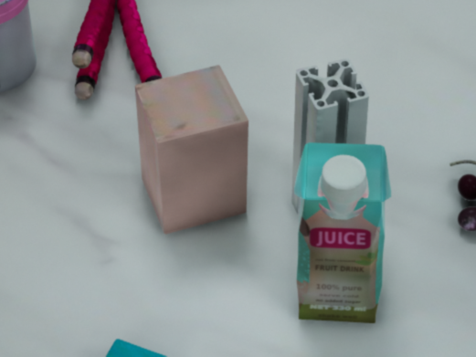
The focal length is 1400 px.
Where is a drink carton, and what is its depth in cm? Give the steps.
Position in the image: (326, 236)
Endpoints: (298, 231), (384, 234)
Span in pixels = sqrt((384 - 298)^2 + (234 - 231)^2) = 86 px
Actual span ≈ 5.6 cm
Distance = focal length * actual span / span in pixels = 1400 * 5.6 / 86 = 91.2 cm
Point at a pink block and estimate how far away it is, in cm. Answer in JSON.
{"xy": [175, 165], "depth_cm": 96.7}
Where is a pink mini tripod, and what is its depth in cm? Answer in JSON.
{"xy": [94, 18], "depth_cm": 111.2}
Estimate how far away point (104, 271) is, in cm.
99.7
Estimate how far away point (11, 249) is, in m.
1.010
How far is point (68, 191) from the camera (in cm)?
104.7
